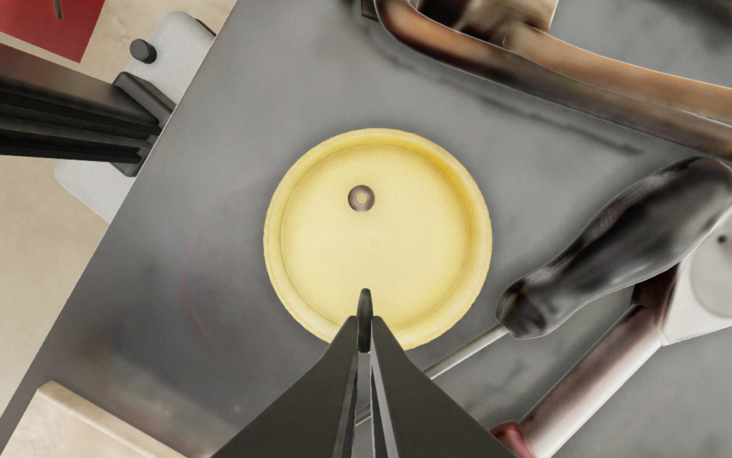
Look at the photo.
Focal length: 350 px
- I'm the arm. In my wrist camera, how far is the black screwdriver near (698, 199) above or below where I'm pointing?
a: down 0.035 metres
b: up 0.035 metres
- b
- Give the two-axis move, ignoring depth, that centers the gripper on the small round nut.
a: right 0.001 metres, up 0.025 metres
b: right 0.001 metres, down 0.025 metres
- a
- distance left right from fingers to the black screwdriver?
a: left 0.119 metres
b: right 0.119 metres
- b
- Forward distance along the approach axis, fingertips to the black screwdriver?
a: 0.029 metres
b: 0.015 metres
c: 0.008 metres
- a
- Suppose you drive the end effector forward by 0.02 metres. Would you still come up short of the small round nut?
a: No
b: Yes
- b
